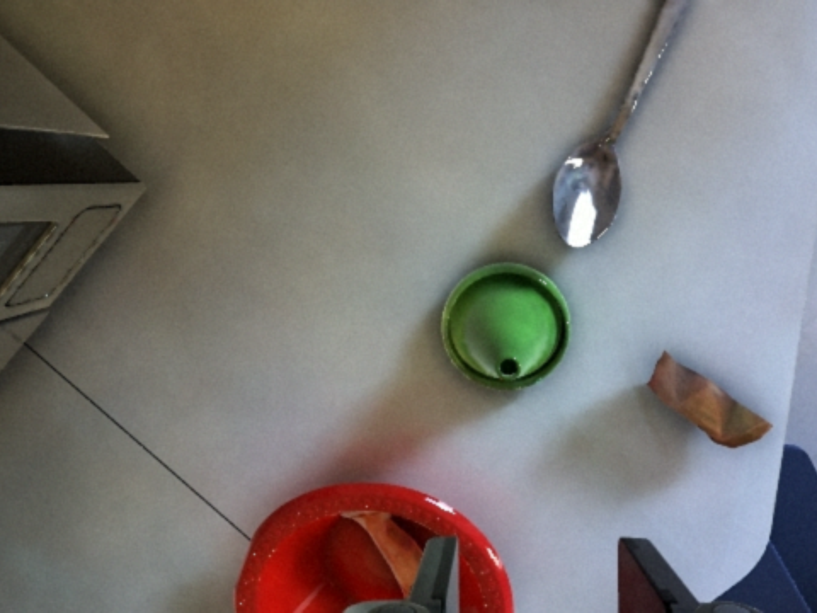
<question>Along the gripper's forward direction, how far do the fingertips have left to the green cone funnel, in meters? Number only.</question>
<answer>0.147</answer>
<question>State the lateral offset of the green cone funnel with respect to the gripper tips. Measure in meters. Number only. Count right as positive.</question>
<answer>-0.011</answer>
<question>Give the vertical distance between the gripper's pointing direction and the brown packet near column 702, row 409 in the hand-mounted camera view. Measure in meters. Number only. Positive means down.</question>
<answer>-0.019</answer>
